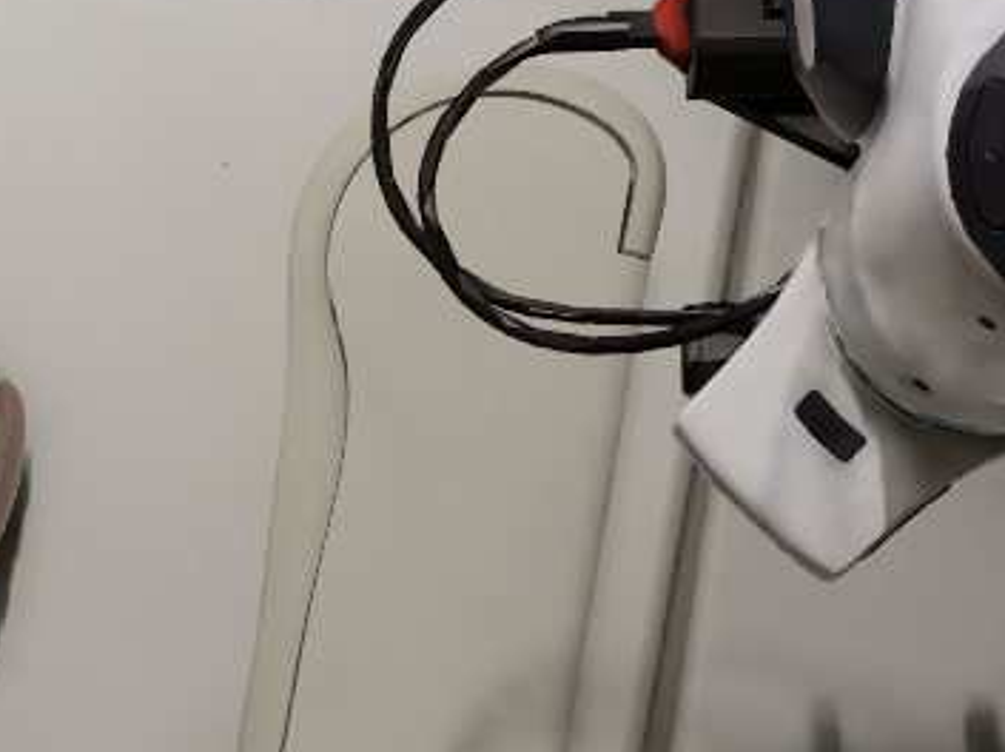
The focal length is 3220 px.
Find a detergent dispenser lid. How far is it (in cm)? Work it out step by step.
Location: (439, 679)
Endpoints: (330, 517), (600, 543)
Apparent span = √((600 - 330)² + (543 - 517)²) = 271 px
Real span ≈ 10.2 cm
Distance = focal length × real span / apparent span = 3220 × 10.2 / 271 = 121.2 cm
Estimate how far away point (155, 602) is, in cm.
122.9
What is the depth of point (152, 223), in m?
1.24
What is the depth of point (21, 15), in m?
1.25
